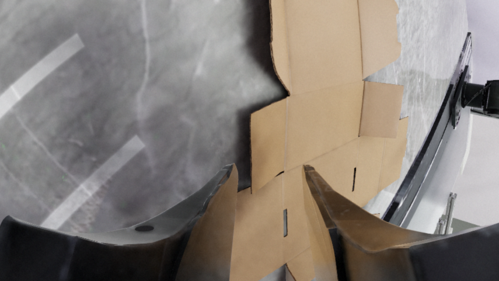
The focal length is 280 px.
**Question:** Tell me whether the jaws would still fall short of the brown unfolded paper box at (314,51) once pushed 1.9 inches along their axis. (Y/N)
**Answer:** Y

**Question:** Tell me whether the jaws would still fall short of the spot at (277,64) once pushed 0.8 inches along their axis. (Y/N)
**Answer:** Y

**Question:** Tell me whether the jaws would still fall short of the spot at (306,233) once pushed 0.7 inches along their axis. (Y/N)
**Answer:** N

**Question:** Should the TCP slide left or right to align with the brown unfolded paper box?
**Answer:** right

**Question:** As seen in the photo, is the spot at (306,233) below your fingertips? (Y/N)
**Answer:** Y

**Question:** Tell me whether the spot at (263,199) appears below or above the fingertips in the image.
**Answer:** below

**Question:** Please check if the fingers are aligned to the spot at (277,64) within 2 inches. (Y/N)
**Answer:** Y

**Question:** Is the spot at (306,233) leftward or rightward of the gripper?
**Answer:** right

